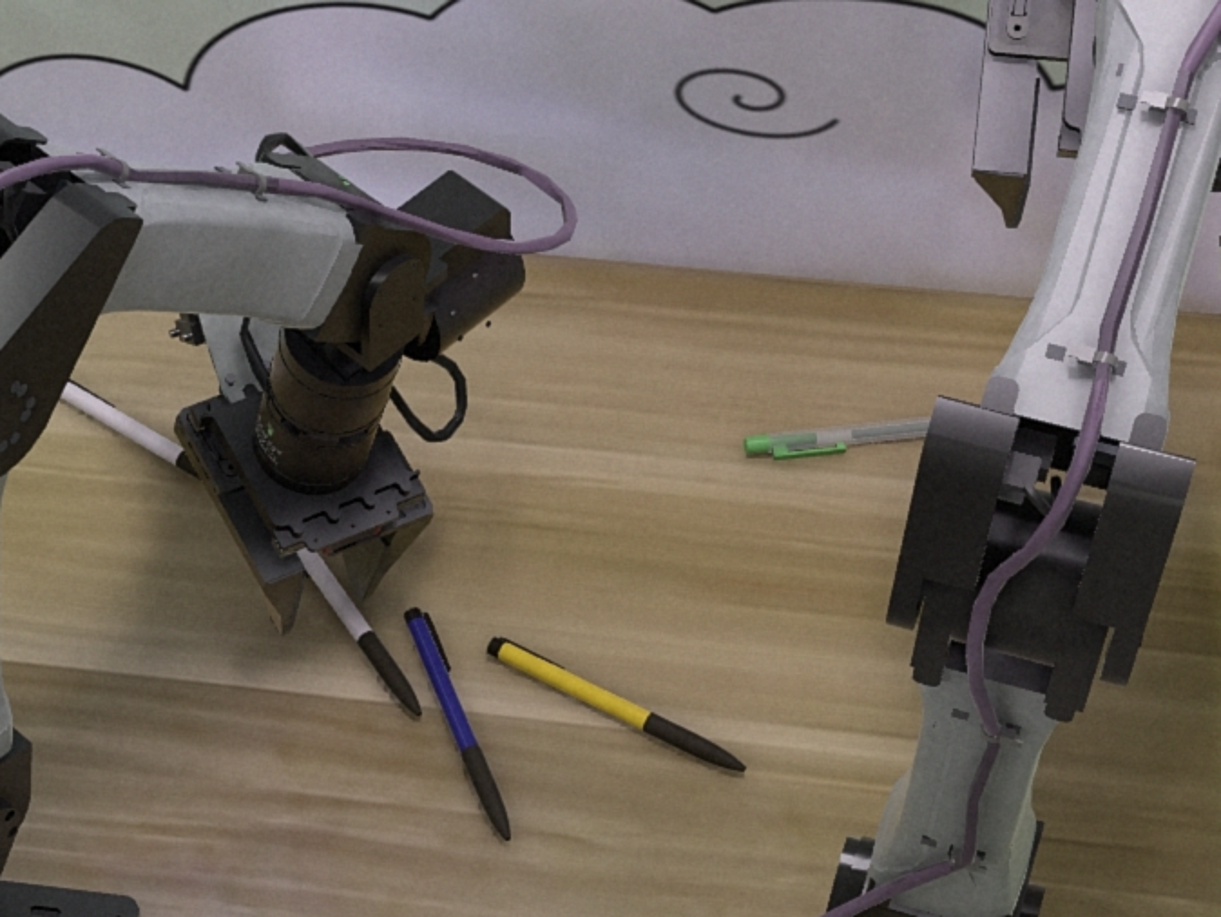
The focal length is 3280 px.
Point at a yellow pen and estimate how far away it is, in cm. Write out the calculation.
Position in the image: (658, 727)
Opposite edges: (487, 641), (744, 770)
Size in pixels = √((744 - 487)² + (770 - 641)²) = 288 px
Physical size ≈ 14.6 cm
Depth = focal length × physical size / size in pixels = 3280 × 14.6 / 288 = 166.3 cm
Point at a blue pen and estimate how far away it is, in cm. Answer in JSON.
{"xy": [417, 624], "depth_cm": 167.4}
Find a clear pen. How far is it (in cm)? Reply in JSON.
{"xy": [783, 450], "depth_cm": 174.1}
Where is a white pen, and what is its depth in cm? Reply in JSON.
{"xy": [370, 647], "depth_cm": 166.6}
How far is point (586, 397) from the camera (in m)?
1.773
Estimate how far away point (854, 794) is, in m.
1.620
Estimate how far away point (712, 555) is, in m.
1.709
